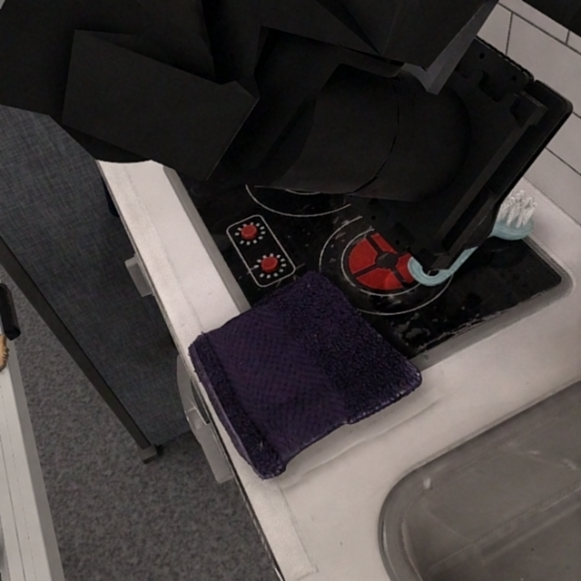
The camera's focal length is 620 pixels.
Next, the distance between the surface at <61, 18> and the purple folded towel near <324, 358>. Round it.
~24 cm

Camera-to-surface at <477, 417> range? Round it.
~35 cm

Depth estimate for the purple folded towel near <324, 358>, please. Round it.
~36 cm

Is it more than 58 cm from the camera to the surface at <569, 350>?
No

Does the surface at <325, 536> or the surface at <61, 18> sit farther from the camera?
The surface at <325, 536>

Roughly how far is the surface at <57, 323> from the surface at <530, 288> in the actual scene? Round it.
~59 cm

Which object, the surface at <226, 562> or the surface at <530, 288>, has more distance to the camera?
The surface at <226, 562>

